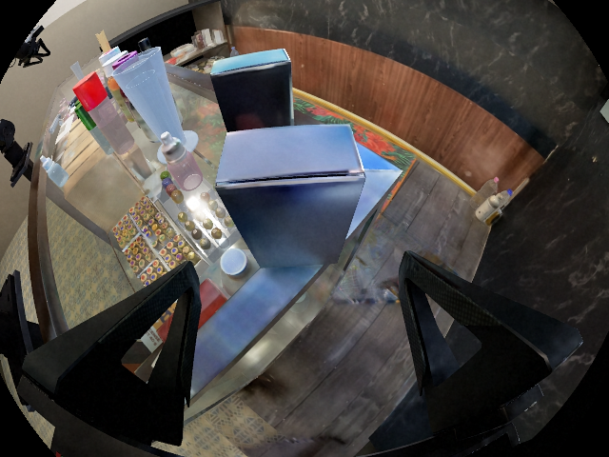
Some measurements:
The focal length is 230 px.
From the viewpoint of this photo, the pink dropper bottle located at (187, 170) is nineteen centimetres away.
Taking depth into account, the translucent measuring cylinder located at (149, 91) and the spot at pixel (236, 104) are nine centimetres apart.
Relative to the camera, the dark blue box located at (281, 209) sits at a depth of ten centimetres.
